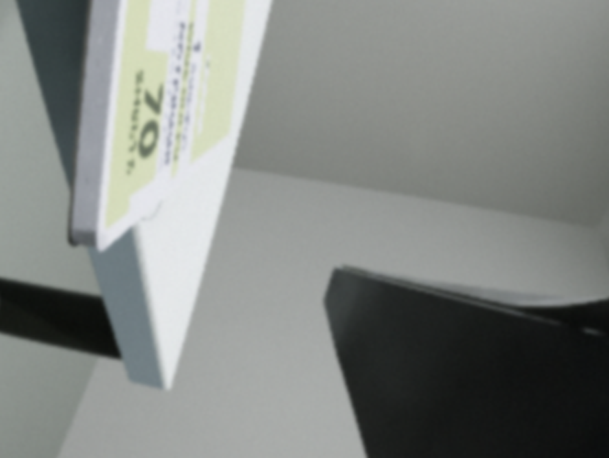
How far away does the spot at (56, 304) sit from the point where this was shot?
approx. 16.4 in
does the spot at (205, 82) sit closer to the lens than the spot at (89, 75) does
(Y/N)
N
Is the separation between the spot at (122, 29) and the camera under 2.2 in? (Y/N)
N
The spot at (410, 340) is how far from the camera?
approx. 3.6 in
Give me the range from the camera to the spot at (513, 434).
approx. 2.6 in
